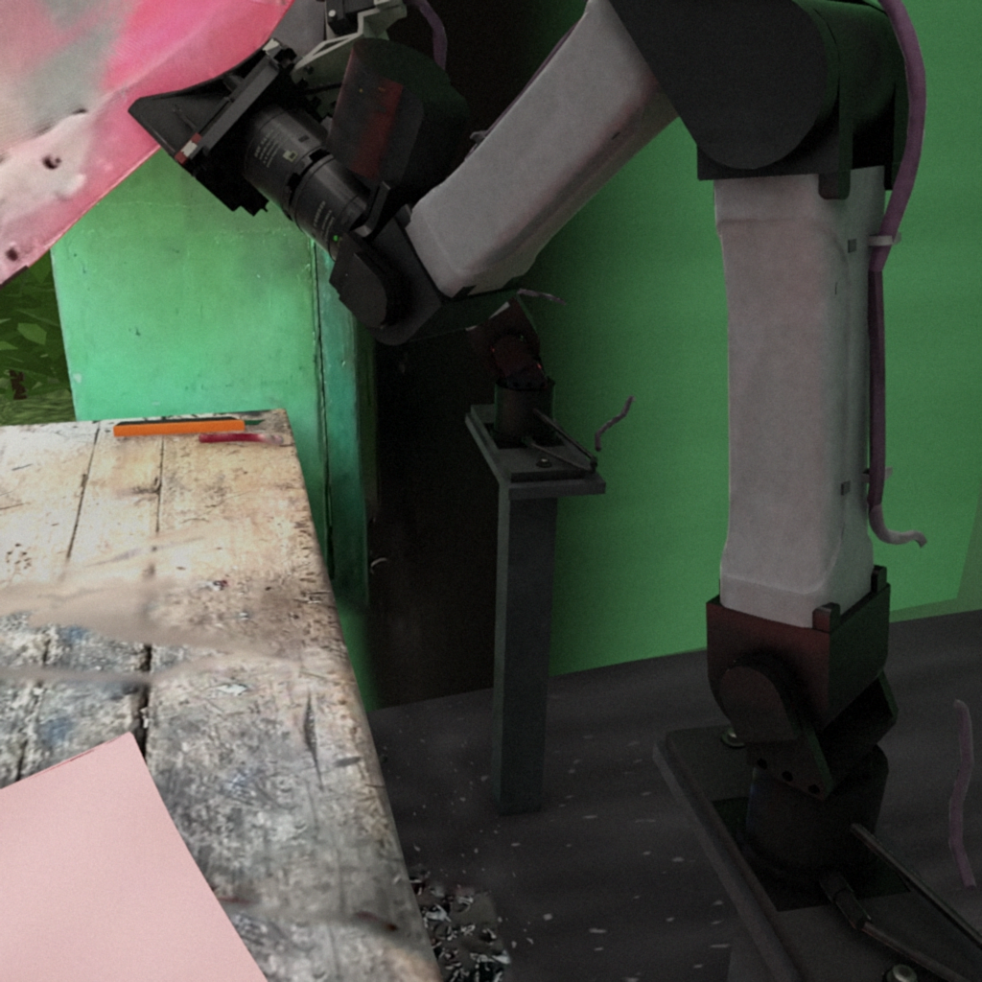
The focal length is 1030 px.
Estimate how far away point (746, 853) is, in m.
0.520
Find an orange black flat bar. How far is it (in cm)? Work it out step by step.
Pixel: (221, 422)
Edges: (113, 429), (262, 421)
Size in the image = √((262 − 113)² + (429 − 421)²) = 149 px
Physical size ≈ 15.4 cm
Depth = focal length × physical size / size in the image = 1030 × 15.4 / 149 = 106.5 cm
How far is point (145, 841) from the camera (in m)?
0.482
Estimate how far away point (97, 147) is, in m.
0.691
